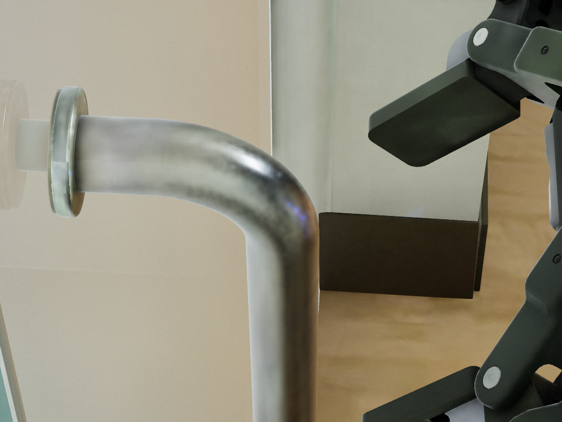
measured depth of point <496, 27>: 0.5 metres
less depth (point <421, 368> vs point <234, 183>): Point <234, 183>
depth to point <511, 212>: 1.8 metres
point <376, 232> camera depth: 1.7 metres
viewer distance to point <505, 288>: 1.8 metres
